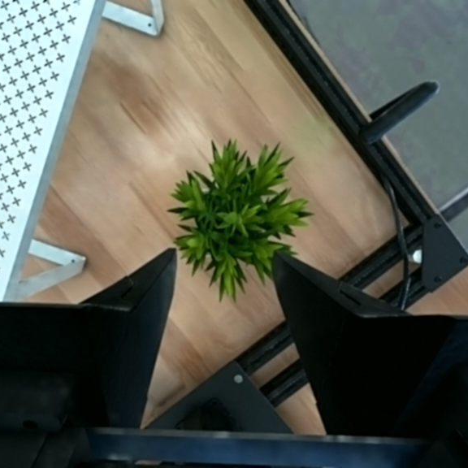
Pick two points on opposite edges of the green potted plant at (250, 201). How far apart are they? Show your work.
True size ≈ 11.4 cm
Opposite edges: (192, 267), (288, 159)
Size in the image = √((288 − 192)² + (267 − 159)²) = 144 px
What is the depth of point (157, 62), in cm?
29.9
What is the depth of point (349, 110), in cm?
28.8
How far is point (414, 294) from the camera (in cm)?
30.2
